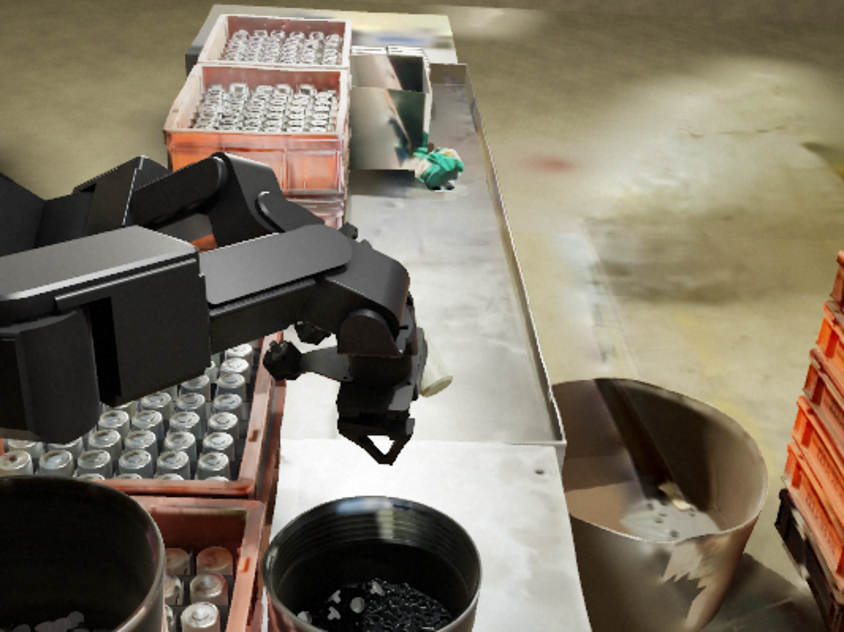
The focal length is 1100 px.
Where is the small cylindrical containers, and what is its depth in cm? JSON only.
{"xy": [273, 43], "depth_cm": 245.6}
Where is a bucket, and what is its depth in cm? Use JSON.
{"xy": [452, 567], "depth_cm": 118.8}
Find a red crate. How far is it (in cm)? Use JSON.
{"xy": [315, 159], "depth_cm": 190.2}
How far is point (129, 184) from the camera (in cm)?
120.1
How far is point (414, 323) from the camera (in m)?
0.954
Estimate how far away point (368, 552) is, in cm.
122.7
